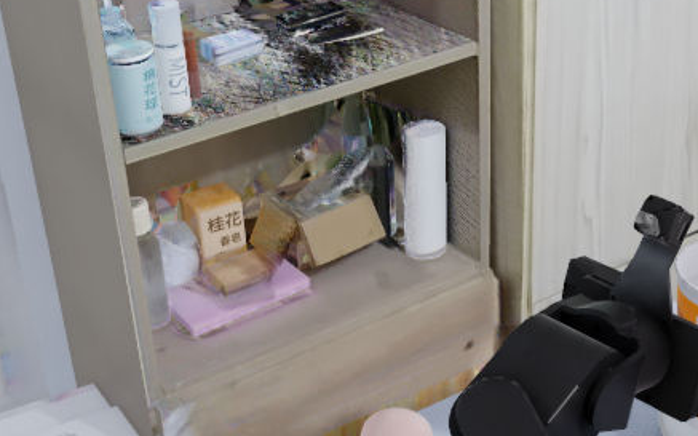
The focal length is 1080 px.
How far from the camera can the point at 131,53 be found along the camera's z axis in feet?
3.487

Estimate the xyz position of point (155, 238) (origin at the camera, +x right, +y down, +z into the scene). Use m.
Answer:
(-0.232, 0.024, 1.301)

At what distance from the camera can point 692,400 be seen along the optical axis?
0.700 meters

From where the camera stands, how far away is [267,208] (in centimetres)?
144.6

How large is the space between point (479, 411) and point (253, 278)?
781 millimetres

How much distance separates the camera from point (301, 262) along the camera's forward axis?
1.435 meters

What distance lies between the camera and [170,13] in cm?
108.7

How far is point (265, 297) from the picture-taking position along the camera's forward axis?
1.367m

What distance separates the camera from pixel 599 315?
684 millimetres

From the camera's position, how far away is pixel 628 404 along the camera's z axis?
665mm

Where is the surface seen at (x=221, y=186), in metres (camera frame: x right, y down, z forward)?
(-0.170, -0.043, 1.433)

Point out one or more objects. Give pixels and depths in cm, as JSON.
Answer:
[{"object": "cardboard box", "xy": [325, 232], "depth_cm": 141.3}, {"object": "white spray bottle", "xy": [174, 56], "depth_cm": 111.1}]

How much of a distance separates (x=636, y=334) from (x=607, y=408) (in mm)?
65

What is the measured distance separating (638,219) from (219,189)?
825 millimetres

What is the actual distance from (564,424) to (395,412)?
1.096ft
